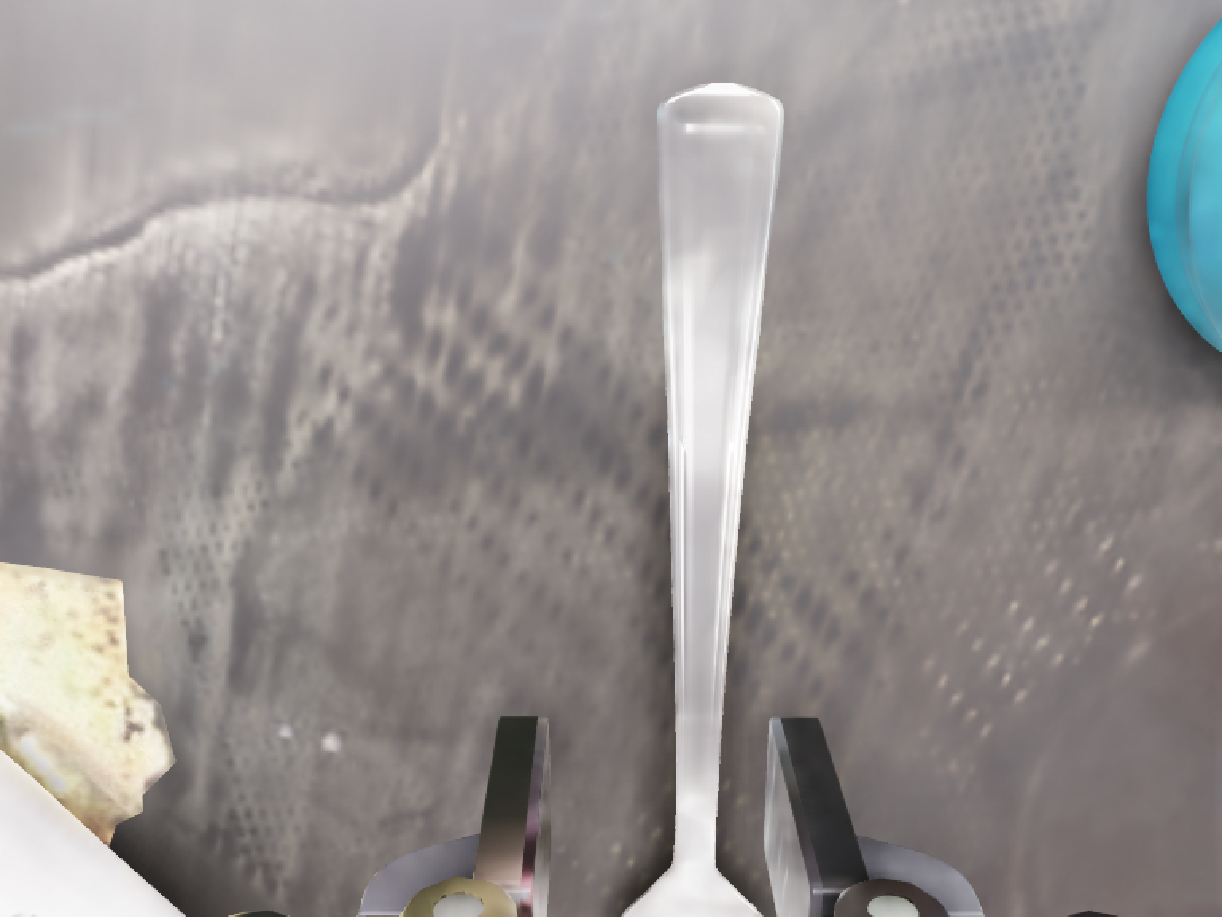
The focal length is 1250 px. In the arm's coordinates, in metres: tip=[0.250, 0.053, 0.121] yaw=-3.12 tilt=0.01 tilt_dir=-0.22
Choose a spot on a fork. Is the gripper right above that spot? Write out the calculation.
Fork: at (707, 271)
Where the gripper would land: (654, 686)
Offset right in the image ≈ 0.006 m
Offset up in the image ≈ 0.066 m
Image right, in the arm's axes = (cos(yaw), sin(yaw)) = (cos(-3.12), sin(-3.12)) = (-1.000, -0.022)
Image up, in the arm's axes = (-sin(yaw), cos(yaw)) = (0.022, -1.000)
Move = offset right × image right + offset up × image up = 0.006 × (-1.000, -0.022) + 0.066 × (0.022, -1.000) = (-0.005, -0.066) m
New position = tip + move = (0.250, 0.053) + (-0.005, -0.066) = (0.245, -0.013) m
Distance to move = √((-0.005)² + (-0.066)²) = 0.066 m
Lined up (within 0.02 m)? 0.066 ≥ 0.02, so no
